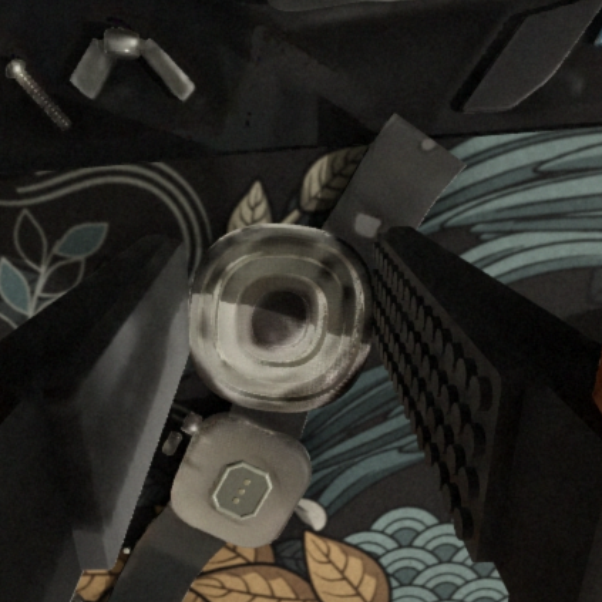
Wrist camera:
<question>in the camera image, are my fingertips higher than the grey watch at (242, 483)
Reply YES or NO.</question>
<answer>YES.</answer>
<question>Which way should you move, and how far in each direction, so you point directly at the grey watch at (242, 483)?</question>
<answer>0.9cm to the left and 5.5cm down to line up with the grey watch at (242, 483).</answer>
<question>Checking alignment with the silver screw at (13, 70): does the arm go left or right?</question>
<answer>left</answer>
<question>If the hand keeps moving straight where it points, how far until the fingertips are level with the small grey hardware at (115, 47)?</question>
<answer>About 3.2cm, forward only.</answer>
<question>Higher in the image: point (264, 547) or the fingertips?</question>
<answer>The fingertips are higher in the image.</answer>
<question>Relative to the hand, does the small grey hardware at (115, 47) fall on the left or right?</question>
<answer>Pretty sure it's left.</answer>
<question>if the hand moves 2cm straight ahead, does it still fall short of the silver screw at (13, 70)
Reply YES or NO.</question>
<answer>YES.</answer>
